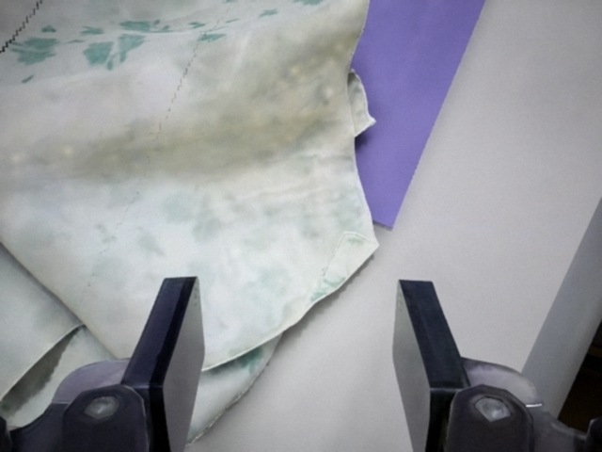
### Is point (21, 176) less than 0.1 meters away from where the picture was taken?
no

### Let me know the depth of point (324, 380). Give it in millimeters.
271 millimeters

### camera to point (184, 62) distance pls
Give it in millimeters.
214 millimeters

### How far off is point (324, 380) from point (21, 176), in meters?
0.149 meters

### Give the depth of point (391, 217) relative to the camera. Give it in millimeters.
273 millimeters

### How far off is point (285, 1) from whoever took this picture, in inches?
9.1 inches

